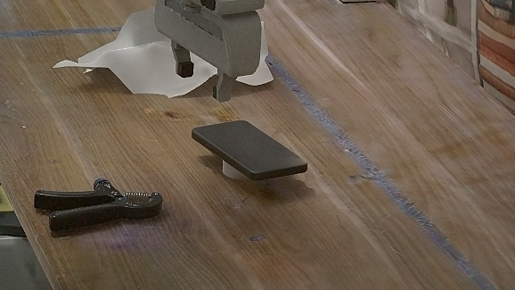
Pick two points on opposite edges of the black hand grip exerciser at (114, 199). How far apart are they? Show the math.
True span ≈ 13.9 cm
Edges: (45, 209), (158, 193)
Apparent span = √((158 - 45)² + (209 - 193)²) = 114 px
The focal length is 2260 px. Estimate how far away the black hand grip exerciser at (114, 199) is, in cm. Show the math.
Depth = focal length × true span / apparent span = 2260 × 13.9 / 114 = 275.6 cm
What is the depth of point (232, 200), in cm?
279.6
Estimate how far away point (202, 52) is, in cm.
272.3
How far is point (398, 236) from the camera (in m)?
2.721
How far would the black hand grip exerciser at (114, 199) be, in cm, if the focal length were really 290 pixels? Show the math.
Depth = focal length × true span / apparent span = 290 × 13.9 / 114 = 35.4 cm
